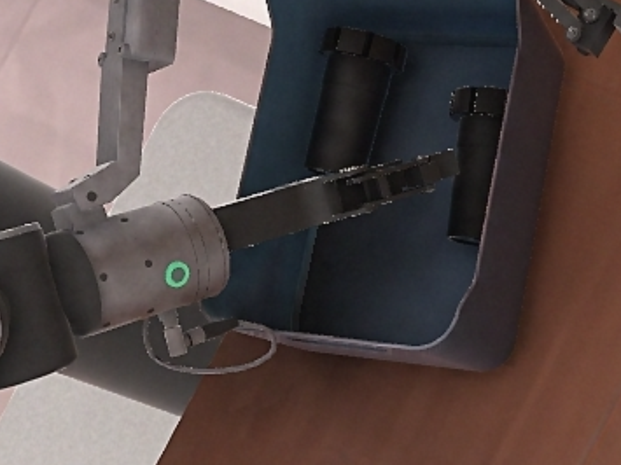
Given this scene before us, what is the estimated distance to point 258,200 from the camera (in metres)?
0.924

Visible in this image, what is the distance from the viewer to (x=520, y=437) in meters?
1.008

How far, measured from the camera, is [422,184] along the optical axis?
3.112 feet

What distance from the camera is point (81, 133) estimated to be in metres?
2.188

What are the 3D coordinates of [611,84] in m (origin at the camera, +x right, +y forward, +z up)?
(0.187, 1.046, 0.092)

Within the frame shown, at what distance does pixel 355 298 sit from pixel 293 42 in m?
0.167

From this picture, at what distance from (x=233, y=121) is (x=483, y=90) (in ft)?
2.569

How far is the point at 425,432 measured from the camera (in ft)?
3.399

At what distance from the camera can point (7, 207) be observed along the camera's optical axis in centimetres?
118.6

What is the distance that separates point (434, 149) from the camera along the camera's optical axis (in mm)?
1084

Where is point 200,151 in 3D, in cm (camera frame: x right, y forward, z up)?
(-11.5, 178.4, 8.5)

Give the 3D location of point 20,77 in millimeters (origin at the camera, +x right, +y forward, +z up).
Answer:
(-380, 2260, 203)

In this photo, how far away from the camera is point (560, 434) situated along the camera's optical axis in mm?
997

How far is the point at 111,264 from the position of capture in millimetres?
873
